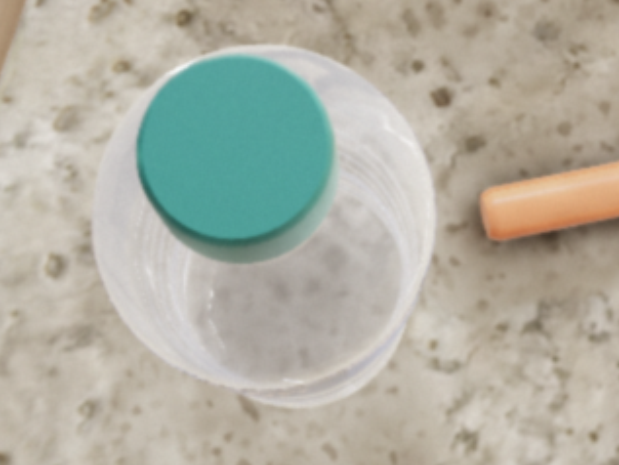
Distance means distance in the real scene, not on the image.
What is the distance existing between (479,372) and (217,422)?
3.04 inches

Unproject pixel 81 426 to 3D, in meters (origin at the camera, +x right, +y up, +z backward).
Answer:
(-0.066, -0.056, -0.388)

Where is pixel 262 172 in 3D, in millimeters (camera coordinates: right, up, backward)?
(-7, 9, -190)

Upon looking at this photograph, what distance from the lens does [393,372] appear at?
38.8cm

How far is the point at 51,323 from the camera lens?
0.394 meters

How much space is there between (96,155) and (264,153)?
0.719ft

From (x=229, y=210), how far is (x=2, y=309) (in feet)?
0.726

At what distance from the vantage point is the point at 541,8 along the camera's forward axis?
0.406 m

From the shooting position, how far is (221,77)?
193 mm

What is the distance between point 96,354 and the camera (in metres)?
0.392

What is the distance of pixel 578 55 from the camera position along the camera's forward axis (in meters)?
0.403

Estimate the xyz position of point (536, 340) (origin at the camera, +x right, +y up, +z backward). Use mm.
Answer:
(66, -32, -388)

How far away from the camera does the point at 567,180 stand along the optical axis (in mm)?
379

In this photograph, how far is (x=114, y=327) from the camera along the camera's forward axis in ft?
1.289

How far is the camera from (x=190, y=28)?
408mm
